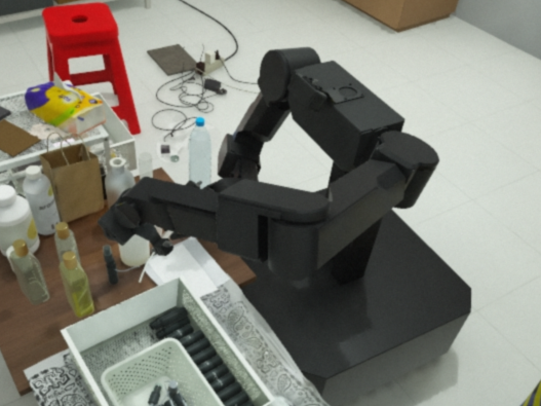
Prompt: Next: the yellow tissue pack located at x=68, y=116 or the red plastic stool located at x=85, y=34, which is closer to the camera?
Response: The yellow tissue pack

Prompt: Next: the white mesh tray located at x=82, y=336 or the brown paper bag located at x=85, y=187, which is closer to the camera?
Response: The white mesh tray

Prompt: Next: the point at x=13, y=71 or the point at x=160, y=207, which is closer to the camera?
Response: The point at x=160, y=207

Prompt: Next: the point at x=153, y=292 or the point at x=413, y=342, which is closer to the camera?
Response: The point at x=153, y=292

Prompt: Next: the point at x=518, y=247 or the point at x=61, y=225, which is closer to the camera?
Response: The point at x=61, y=225

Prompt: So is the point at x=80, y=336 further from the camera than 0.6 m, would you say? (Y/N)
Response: Y

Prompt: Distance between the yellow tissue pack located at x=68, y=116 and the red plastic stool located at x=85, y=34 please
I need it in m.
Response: 0.81 m

